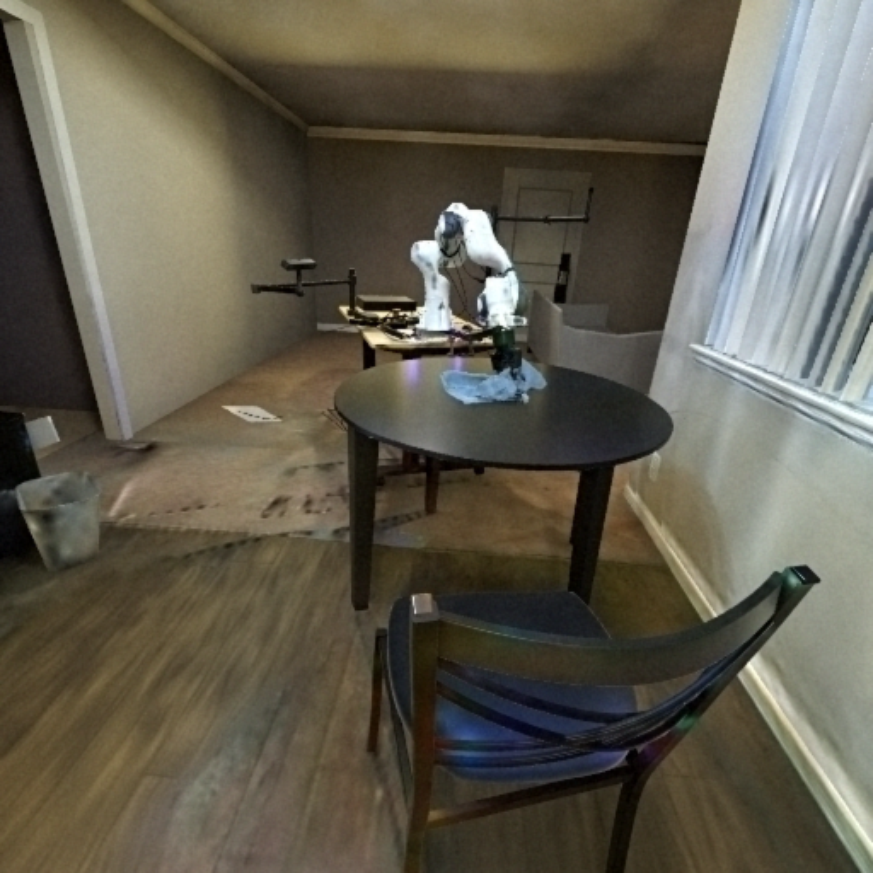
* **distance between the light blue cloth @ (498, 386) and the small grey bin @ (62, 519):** 5.3 feet
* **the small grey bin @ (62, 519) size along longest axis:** 1.2 feet
